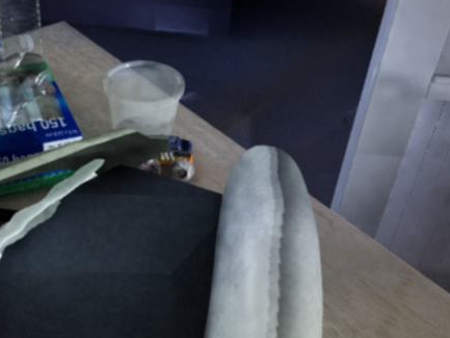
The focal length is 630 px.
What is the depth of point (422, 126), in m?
1.197
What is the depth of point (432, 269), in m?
1.442
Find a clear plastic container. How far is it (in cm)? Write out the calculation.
Location: (132, 93)
Edge pixels: (104, 90), (178, 102)
Size in pixels = √((178 - 104)² + (102 - 90)²) = 75 px
Real size ≈ 10.4 cm
Depth = focal length · real size / size in pixels = 630 · 10.4 / 75 = 87.4 cm
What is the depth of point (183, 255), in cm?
47.2
